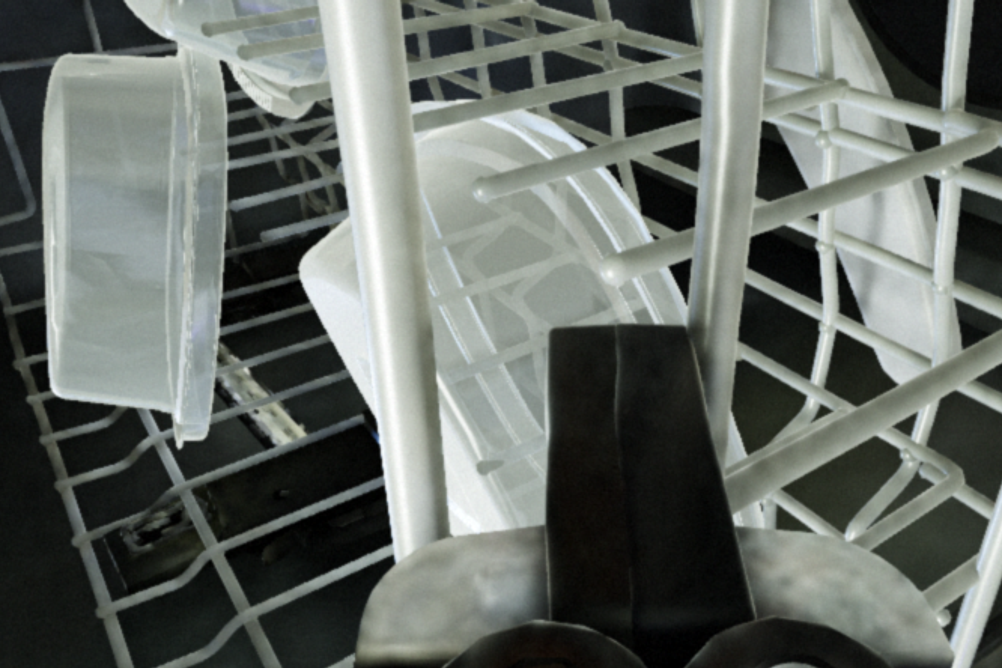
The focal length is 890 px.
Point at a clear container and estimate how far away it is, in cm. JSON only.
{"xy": [128, 268], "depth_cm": 33.3}
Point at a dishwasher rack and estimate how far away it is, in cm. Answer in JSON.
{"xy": [783, 44], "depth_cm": 24.9}
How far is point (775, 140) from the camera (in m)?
0.738
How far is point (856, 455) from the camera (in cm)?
45.7
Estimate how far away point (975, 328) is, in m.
0.571
